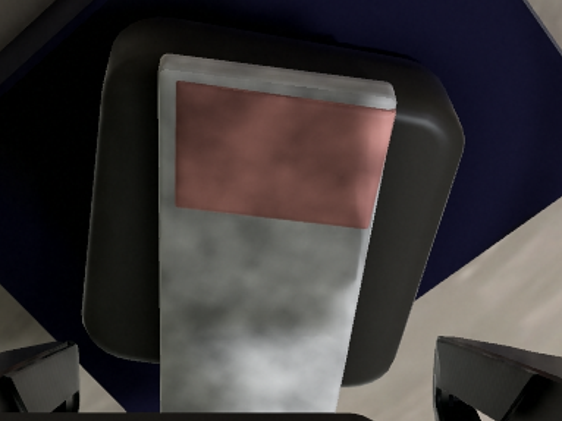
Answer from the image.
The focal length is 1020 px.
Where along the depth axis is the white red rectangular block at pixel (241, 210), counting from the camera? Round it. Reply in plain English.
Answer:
The depth is 23 centimeters.
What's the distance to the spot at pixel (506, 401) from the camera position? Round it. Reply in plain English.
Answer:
Somewhere near 15 centimeters.
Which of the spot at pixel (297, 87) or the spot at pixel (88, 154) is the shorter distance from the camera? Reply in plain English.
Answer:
The spot at pixel (297, 87).
